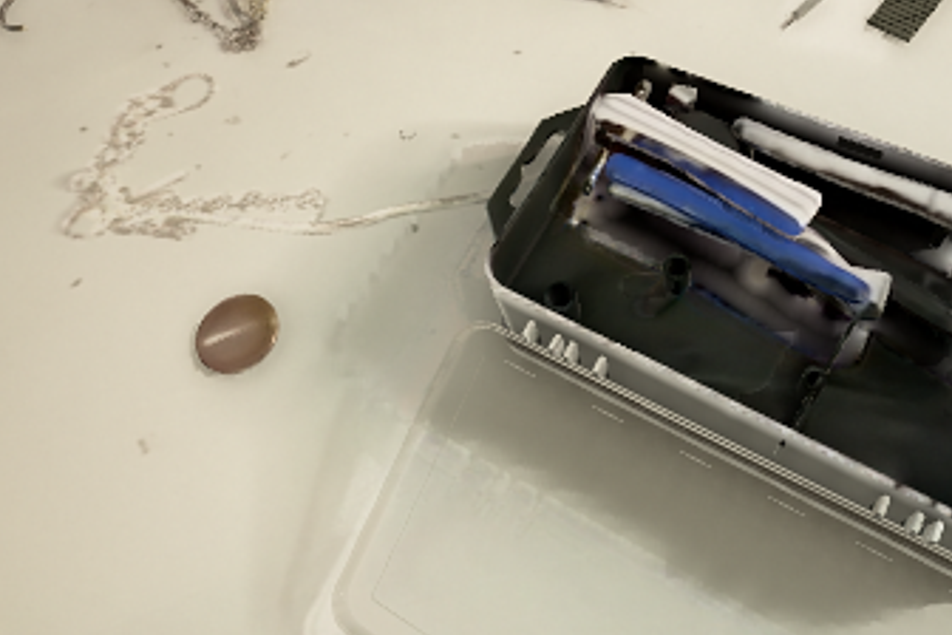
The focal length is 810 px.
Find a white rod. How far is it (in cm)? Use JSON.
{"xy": [950, 205], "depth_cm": 22.3}
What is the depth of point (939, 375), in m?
0.21
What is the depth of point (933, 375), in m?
0.21
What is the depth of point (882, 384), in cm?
21.4
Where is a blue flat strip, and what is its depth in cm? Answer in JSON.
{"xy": [837, 276], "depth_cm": 21.2}
